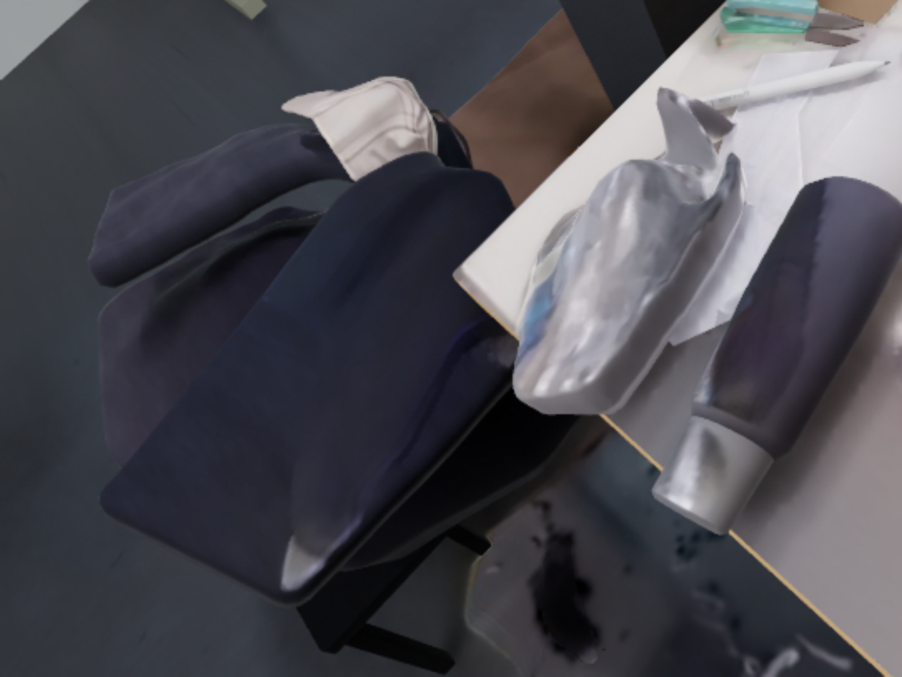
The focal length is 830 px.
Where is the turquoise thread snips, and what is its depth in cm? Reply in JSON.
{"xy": [746, 25], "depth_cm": 59.9}
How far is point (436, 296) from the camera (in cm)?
63.4
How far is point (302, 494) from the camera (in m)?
0.620
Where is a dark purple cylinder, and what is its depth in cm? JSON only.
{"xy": [751, 418], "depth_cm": 38.4}
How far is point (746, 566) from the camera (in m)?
1.127
